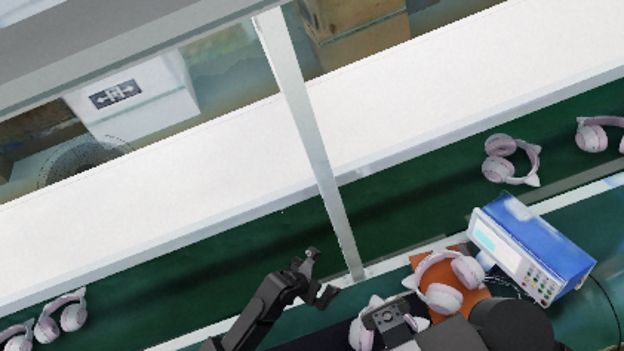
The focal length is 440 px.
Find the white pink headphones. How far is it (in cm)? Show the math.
Pixel: (497, 151)
Endpoints: (487, 157), (539, 161)
Span in the image = √((539 − 487)² + (161 − 157)²) = 52 px
Actual span ≈ 17.1 cm
Distance = focal length × actual span ÷ span in the image = 440 × 17.1 ÷ 52 = 144.7 cm
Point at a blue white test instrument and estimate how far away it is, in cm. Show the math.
Pixel: (513, 249)
Endpoints: (506, 273), (547, 222)
Span in the image = √((547 − 506)² + (273 − 222)²) = 65 px
Actual span ≈ 18.3 cm
Distance = focal length × actual span ÷ span in the image = 440 × 18.3 ÷ 65 = 123.9 cm
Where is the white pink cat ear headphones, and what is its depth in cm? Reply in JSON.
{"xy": [436, 293], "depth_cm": 124.9}
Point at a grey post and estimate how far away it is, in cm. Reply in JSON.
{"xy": [310, 142], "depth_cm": 95.5}
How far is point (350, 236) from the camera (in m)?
1.245
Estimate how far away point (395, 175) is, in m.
1.674
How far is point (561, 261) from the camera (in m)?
1.122
